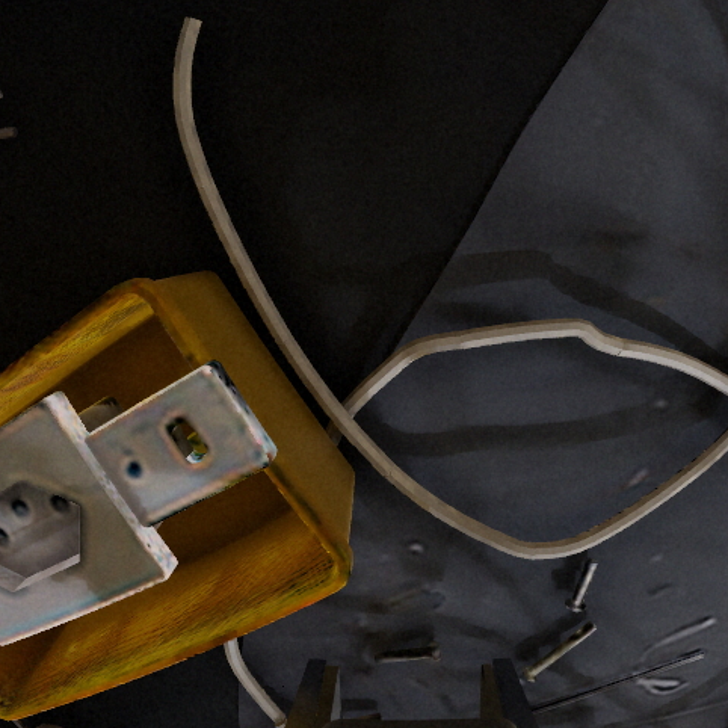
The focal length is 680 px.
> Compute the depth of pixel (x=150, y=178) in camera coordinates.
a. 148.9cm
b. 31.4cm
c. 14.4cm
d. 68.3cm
c.
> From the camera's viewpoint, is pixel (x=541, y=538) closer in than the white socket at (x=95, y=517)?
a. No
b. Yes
a.
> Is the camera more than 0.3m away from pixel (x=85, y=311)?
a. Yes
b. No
b.
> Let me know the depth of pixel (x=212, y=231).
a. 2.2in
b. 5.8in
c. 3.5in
b.
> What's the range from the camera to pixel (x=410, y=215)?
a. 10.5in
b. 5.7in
b.
